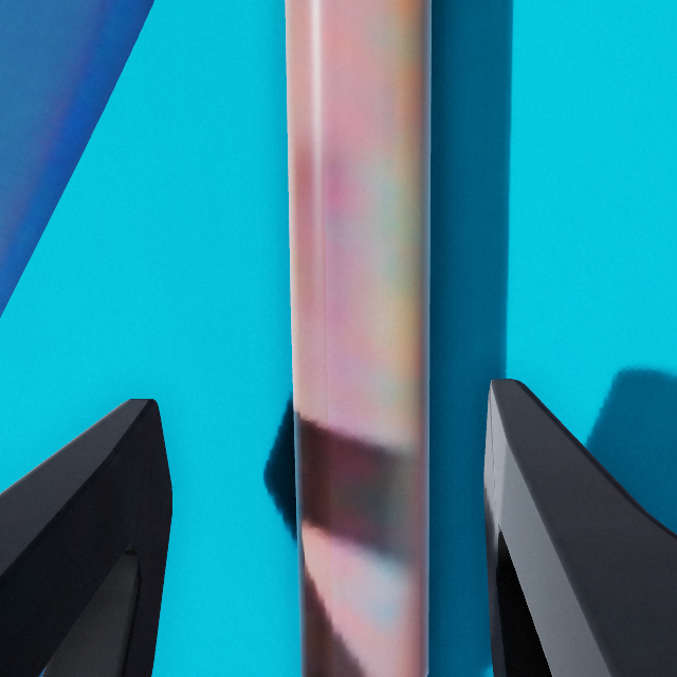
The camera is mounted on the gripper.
The surface at (19, 337) lies roughly 4.0 centimeters from the fingertips.
